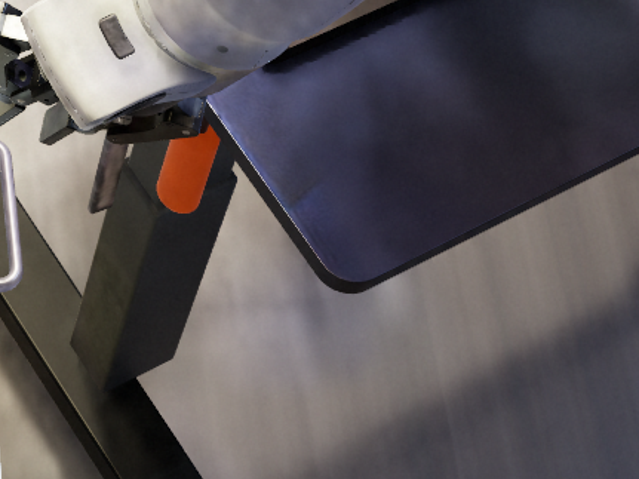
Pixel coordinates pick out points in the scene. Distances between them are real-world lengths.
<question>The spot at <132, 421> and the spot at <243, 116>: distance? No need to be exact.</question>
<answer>0.7 meters</answer>
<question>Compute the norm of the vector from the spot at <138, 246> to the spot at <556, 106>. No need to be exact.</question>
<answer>0.5 meters</answer>
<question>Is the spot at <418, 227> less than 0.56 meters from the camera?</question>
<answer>no</answer>
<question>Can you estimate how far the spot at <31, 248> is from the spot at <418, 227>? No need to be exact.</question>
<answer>0.8 meters</answer>
